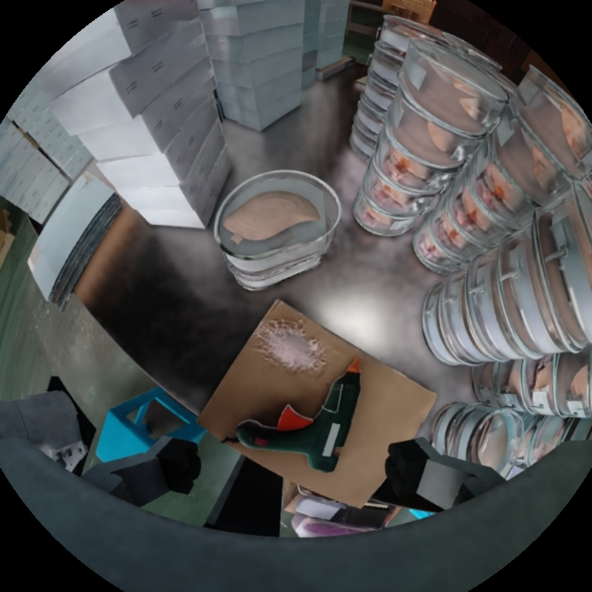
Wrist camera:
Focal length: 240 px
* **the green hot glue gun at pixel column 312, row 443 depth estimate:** 0.290 m
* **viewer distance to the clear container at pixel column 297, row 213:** 0.279 m
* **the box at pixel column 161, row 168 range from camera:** 0.243 m
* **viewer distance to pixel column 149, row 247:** 0.400 m
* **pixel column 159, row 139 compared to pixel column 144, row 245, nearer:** pixel column 159, row 139
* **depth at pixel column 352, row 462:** 0.310 m
